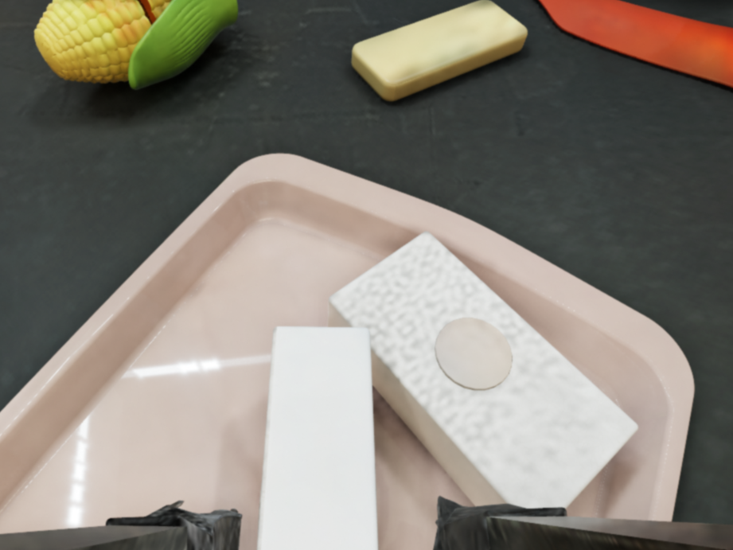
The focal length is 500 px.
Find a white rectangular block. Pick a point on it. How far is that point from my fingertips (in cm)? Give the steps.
Where the fingertips would meet: at (334, 527), depth ~ 10.4 cm
White rectangular block: at (325, 491), depth ~ 9.2 cm
Ahead = object depth - fingertip depth = 9.2 - 10.4 = -1.2 cm
Right of the fingertips ~ -0.2 cm
Down from the fingertips ~ -1.3 cm
Distance = sqrt(ahead**2 + right**2 + down**2) = sqrt((-1.2)**2 + (-0.2)**2 + (-1.3)**2) = 1.8 cm
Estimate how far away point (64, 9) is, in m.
0.173
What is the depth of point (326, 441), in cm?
9.6
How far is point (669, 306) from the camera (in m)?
0.159
